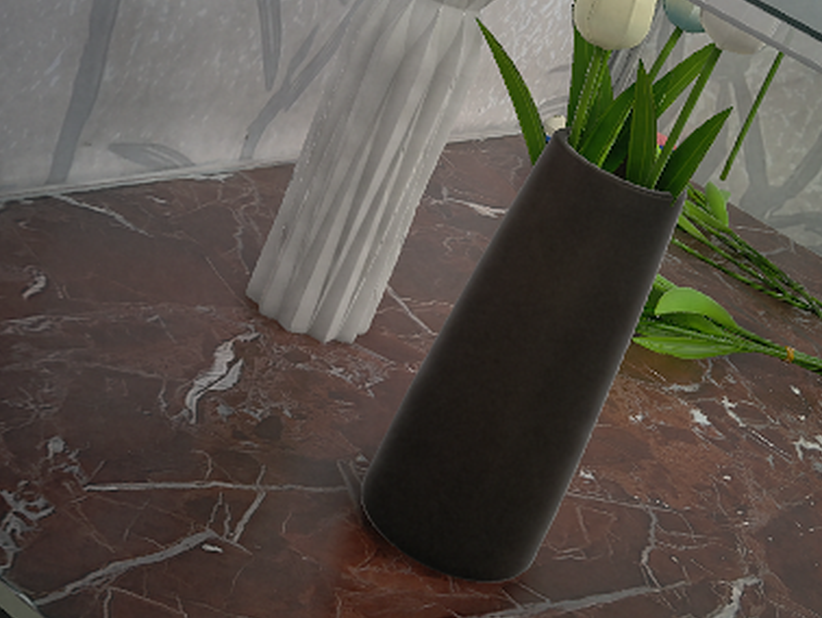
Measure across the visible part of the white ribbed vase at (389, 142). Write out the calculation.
Physical span ~ 7.7 cm
Opposite edges: (315, 113), (436, 161)
Apparent span = sqrt((436 - 315)**2 + (161 - 113)**2) = 130 px
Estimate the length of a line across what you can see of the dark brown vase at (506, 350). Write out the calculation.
Physical span ~ 8.6 cm
Opposite edges: (445, 320), (605, 400)
Apparent span = sqrt((605 - 445)**2 + (400 - 320)**2) = 179 px
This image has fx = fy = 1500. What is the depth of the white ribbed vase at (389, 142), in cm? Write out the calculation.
Depth = focal length * physical span / apparent span = 1500 * 7.7 / 130 = 88.8 cm
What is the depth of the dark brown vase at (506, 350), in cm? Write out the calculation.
Depth = focal length * physical span / apparent span = 1500 * 8.6 / 179 = 72.1 cm
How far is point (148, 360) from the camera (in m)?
0.80
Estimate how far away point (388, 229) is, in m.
0.89
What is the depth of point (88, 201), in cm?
93.8
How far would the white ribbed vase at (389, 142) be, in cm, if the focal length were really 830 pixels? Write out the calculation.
Depth = focal length * physical span / apparent span = 830 * 7.7 / 130 = 49.2 cm
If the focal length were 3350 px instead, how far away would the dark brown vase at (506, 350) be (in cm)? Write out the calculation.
Depth = focal length * physical span / apparent span = 3350 * 8.6 / 179 = 160.9 cm
